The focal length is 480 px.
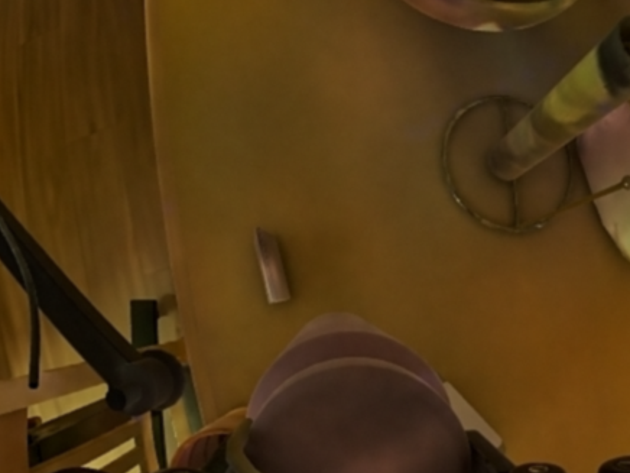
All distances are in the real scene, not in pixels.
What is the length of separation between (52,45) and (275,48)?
1.265m

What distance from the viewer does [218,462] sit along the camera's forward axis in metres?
0.097

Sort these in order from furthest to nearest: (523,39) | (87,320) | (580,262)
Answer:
1. (523,39)
2. (580,262)
3. (87,320)

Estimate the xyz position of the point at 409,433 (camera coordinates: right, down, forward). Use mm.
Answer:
(22, 46, 104)

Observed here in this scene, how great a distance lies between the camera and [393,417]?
0.105 meters

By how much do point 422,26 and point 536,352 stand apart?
39.8 cm

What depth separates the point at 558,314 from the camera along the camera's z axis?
0.476 meters

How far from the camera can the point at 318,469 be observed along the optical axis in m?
0.103

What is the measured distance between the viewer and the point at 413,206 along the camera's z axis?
1.638ft

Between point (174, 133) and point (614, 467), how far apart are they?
527 millimetres

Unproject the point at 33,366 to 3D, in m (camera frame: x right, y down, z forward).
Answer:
(-0.125, 0.055, 0.180)

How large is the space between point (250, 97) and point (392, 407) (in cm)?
47.2

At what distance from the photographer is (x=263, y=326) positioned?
0.491m

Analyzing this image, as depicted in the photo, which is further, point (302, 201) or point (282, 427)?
point (302, 201)

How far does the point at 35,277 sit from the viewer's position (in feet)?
0.897

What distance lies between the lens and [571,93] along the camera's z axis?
0.961 ft

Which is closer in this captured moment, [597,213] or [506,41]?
[597,213]
